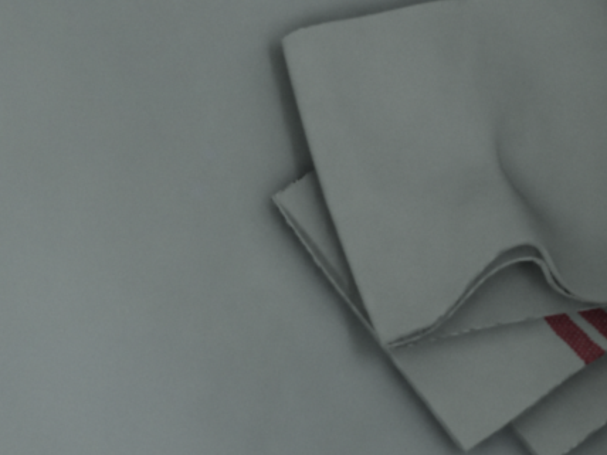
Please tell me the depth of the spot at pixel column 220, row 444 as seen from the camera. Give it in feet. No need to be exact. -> 5
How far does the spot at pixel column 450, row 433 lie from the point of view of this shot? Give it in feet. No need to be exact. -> 5
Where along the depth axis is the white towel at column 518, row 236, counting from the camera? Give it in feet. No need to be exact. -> 5
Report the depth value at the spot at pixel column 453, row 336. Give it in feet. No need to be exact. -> 5
